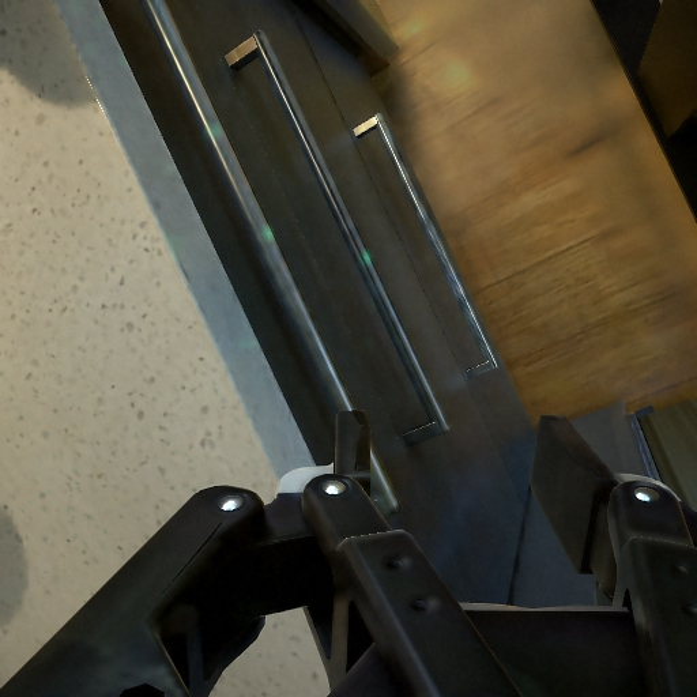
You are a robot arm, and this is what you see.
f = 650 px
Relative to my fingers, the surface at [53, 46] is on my left.
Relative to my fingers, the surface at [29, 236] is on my left.
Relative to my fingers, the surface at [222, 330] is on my left.
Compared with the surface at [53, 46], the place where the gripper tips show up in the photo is lower.
